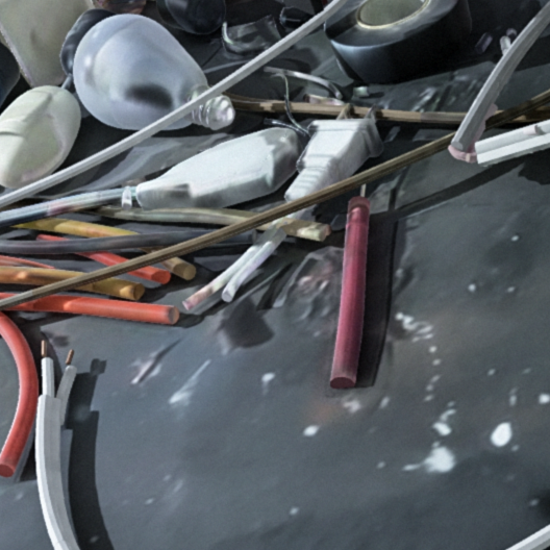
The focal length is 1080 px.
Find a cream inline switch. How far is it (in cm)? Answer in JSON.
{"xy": [44, 126], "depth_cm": 50.4}
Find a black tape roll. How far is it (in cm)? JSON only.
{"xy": [418, 22], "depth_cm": 46.1}
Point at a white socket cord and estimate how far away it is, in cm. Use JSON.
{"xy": [228, 165], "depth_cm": 44.0}
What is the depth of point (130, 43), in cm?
48.6
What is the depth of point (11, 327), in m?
0.421
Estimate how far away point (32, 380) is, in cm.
39.3
